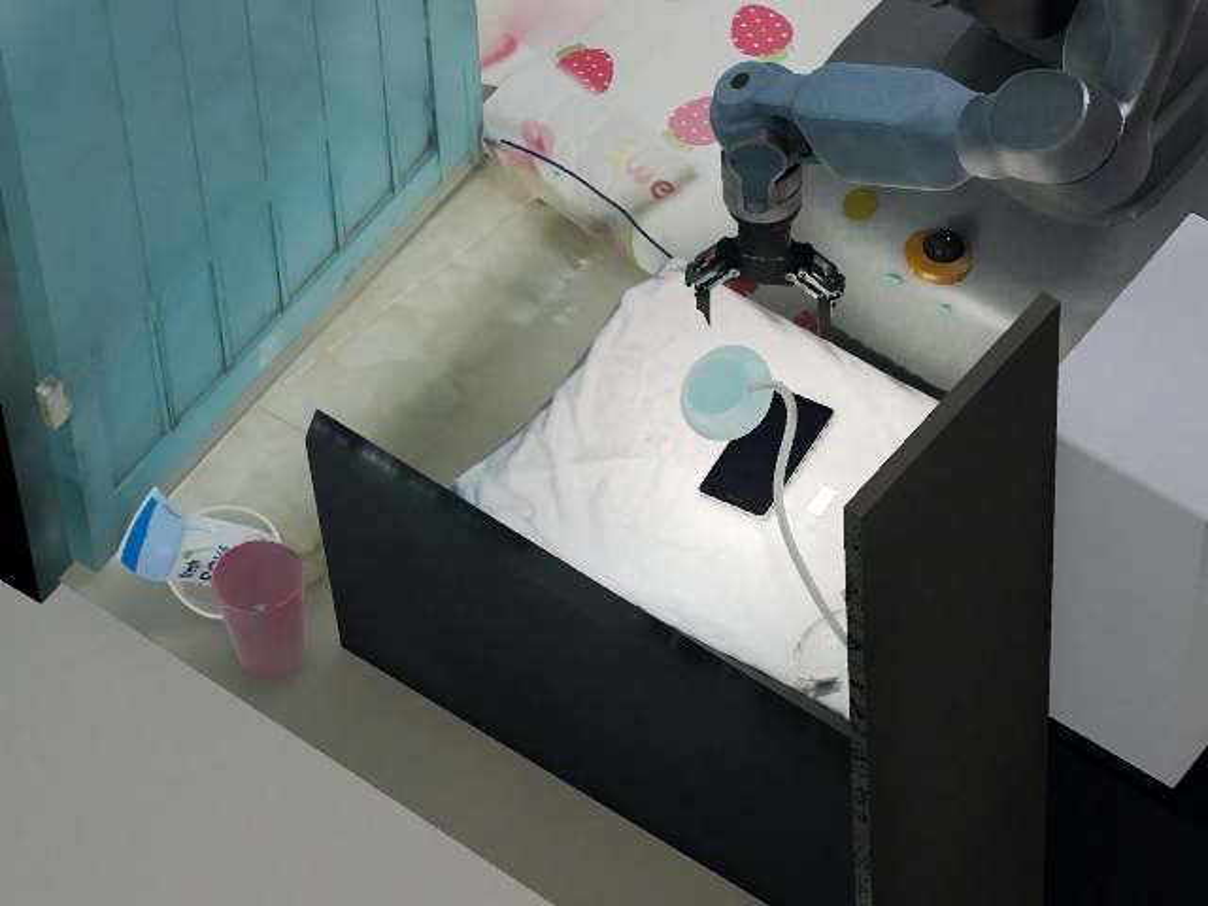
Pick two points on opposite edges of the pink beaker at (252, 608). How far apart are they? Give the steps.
Actual size ≈ 8.5 cm
Edge pixels: (220, 610), (303, 607)
Size in the image = √((303 − 220)² + (610 − 607)²) = 83 px
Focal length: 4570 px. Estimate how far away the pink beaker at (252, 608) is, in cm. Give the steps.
Distance from the camera = focal length × actual size ÷ size in the image = 4570 × 8.5 ÷ 83 = 468.0 cm
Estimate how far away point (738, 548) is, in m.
4.437
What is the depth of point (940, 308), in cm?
450.7
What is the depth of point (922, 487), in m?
3.653
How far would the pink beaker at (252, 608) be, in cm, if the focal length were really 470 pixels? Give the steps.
Distance from the camera = focal length × actual size ÷ size in the image = 470 × 8.5 ÷ 83 = 48.1 cm
